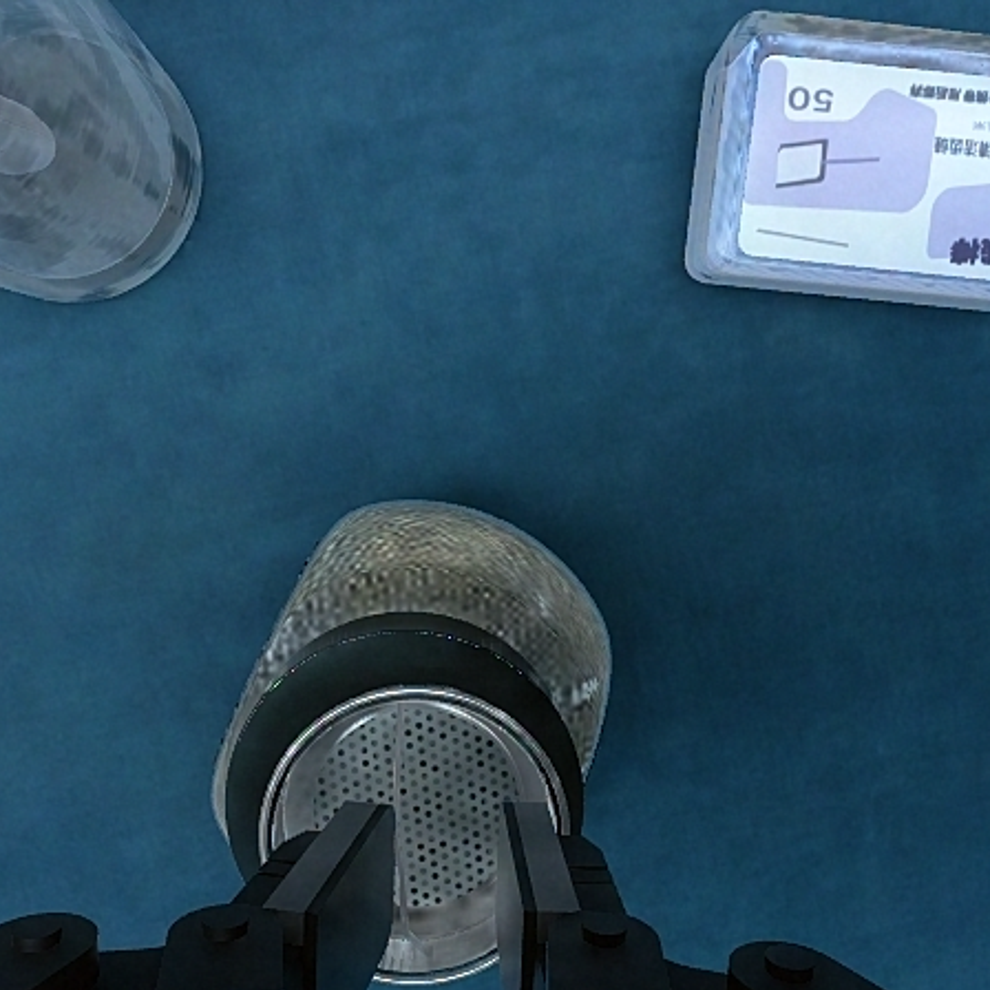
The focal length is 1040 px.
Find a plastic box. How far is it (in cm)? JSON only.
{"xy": [909, 131], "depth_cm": 23.8}
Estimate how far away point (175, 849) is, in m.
0.285
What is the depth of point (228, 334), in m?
0.270
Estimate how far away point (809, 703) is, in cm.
28.5
